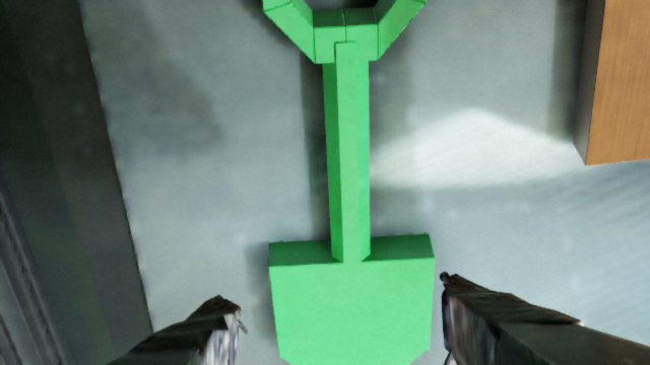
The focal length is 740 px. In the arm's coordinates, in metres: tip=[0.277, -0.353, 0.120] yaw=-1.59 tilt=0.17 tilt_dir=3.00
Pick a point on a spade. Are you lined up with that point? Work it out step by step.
Spade: at (387, 292)
Where the gripper would land: (329, 129)
Gap right in the picture ≈ 0.017 m
Gap up in the picture ≈ -0.061 m
Picture right, in the arm's axes = (cos(yaw), sin(yaw)) = (cos(-1.59), sin(-1.59)) = (-0.019, -1.000)
Picture up, in the arm's axes = (-sin(yaw), cos(yaw)) = (1.000, -0.019)
Move = gap right × picture right + gap up × picture up = 0.017 × (-0.019, -1.000) + (-0.061) × (1.000, -0.019) = (-0.061, -0.016) m
Target = tip + move = (0.277, -0.353) + (-0.061, -0.016) = (0.216, -0.369) m
Distance to move = √((-0.061)² + (-0.016)²) = 0.063 m
Lined up (within 0.02 m)? 0.063 ≥ 0.02, so no
